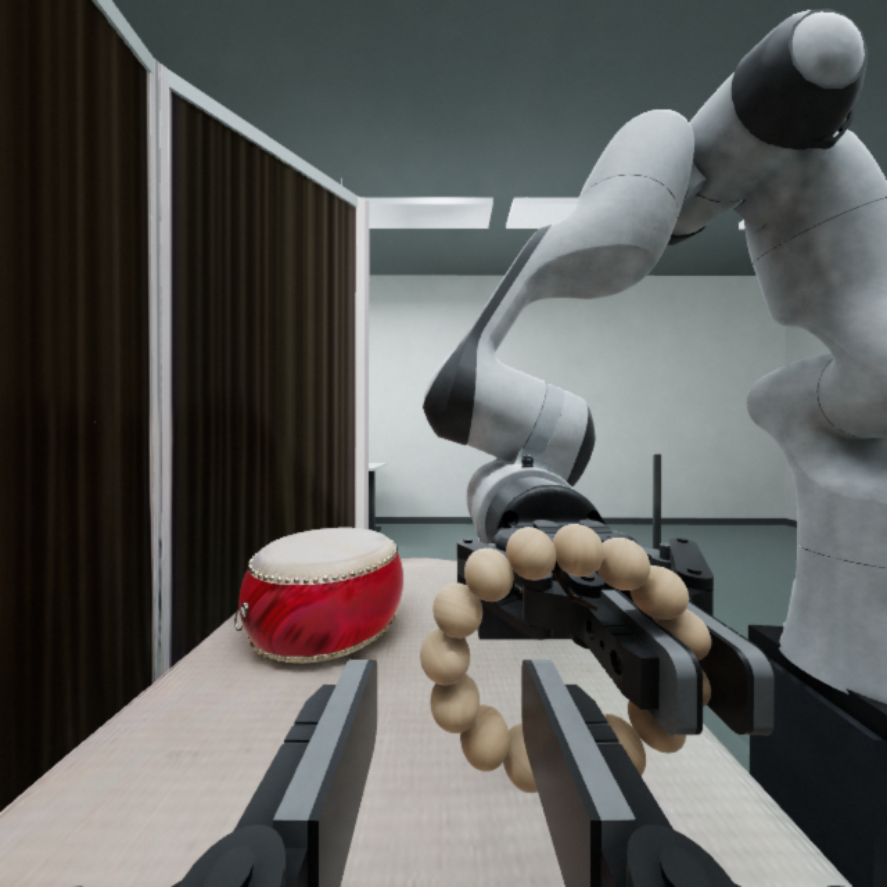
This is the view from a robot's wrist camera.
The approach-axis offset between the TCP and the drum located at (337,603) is 33 centimeters.
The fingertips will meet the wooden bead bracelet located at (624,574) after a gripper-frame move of 5 centimeters to the right, 3 centimeters up and 1 centimeter forward.
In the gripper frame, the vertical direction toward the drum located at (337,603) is down.
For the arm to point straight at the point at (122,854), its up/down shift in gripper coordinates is 22 centimeters down.
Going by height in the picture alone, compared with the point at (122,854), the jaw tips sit higher.
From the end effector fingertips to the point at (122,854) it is 35 centimeters.
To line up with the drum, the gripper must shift left.
